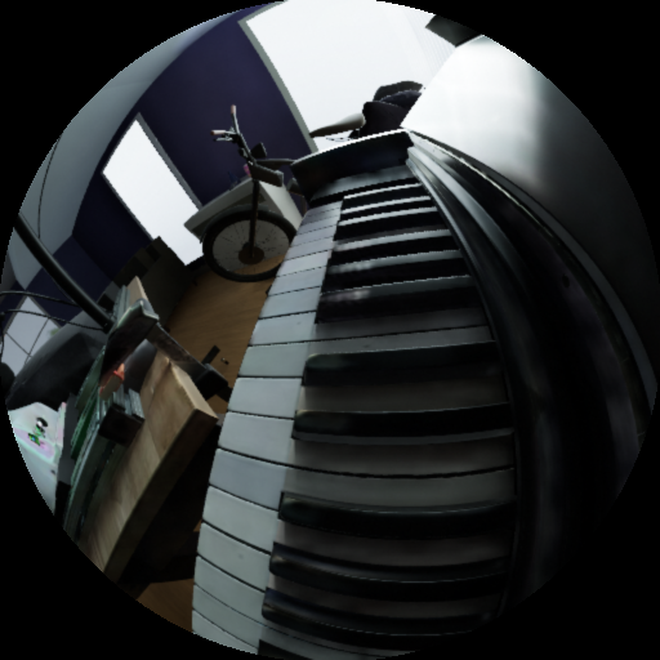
Distance from pixel (141, 496) to the white key at (285, 304)? Roughly is fine. Say it as you would aloud.
Eight inches
Distance from pixel (160, 526) to pixel (426, 161)? Roughly is fine. Say it as you would aloud.
Nineteen inches
Distance from pixel (357, 353) to pixel (298, 237)? Roughly is fine. Say it as you would aloud.
Seven inches
Find out if the white key at (285, 304) is farther than 3 inches from the camera
True or false?
True
If I'm looking through this camera, how far away is pixel (160, 526)? Roughly is fine. Say it as you would aloud.
Five inches
